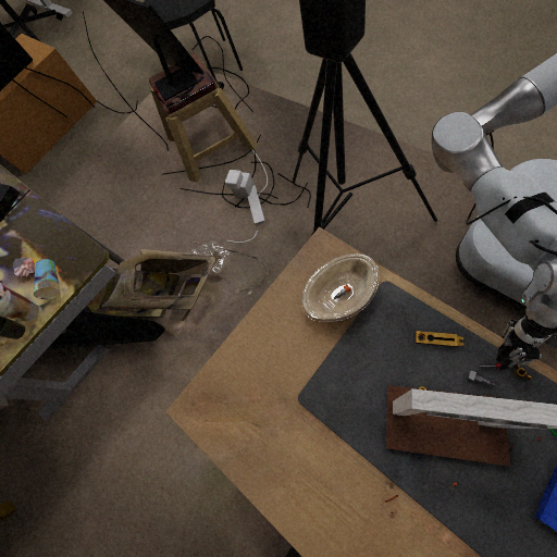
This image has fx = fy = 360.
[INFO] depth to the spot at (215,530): 1.5 m
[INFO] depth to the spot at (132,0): 1.5 m
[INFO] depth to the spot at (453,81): 2.1 m
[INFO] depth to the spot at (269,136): 2.2 m
